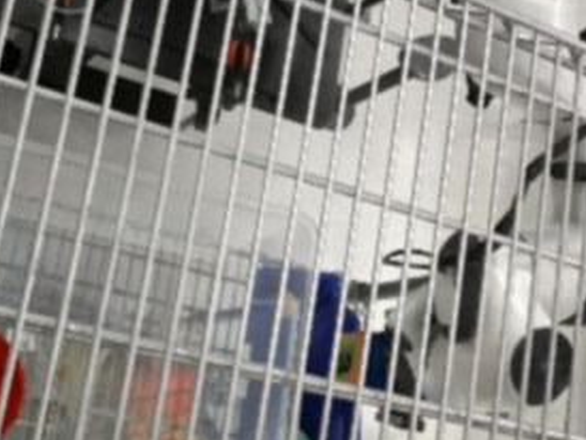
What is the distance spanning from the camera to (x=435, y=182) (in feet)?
8.452

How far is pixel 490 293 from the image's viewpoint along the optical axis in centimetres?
95.0

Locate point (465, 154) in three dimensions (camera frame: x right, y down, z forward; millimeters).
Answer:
(439, -166, 2636)

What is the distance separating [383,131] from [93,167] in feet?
6.667

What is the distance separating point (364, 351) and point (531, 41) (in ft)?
0.858

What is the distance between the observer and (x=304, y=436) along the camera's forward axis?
142.2 centimetres

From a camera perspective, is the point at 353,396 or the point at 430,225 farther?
the point at 430,225

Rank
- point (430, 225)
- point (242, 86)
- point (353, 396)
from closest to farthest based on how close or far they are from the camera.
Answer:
point (353, 396)
point (242, 86)
point (430, 225)

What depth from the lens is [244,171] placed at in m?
2.318

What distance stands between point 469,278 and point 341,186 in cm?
38.6

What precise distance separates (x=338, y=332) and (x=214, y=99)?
0.149 metres

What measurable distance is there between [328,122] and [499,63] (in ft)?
2.040

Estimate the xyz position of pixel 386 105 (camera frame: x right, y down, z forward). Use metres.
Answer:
(0.228, -0.281, 2.538)

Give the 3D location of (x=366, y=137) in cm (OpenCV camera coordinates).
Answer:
(4.4, -4.9, 61.3)

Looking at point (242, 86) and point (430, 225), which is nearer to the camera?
point (242, 86)

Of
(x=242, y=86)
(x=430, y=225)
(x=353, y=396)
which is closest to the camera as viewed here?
(x=353, y=396)

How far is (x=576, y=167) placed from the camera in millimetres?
975

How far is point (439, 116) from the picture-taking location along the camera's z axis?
2.614 meters

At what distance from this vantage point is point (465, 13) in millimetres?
666

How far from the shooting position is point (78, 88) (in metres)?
2.061

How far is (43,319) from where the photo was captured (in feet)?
1.653

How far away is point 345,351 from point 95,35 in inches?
21.37
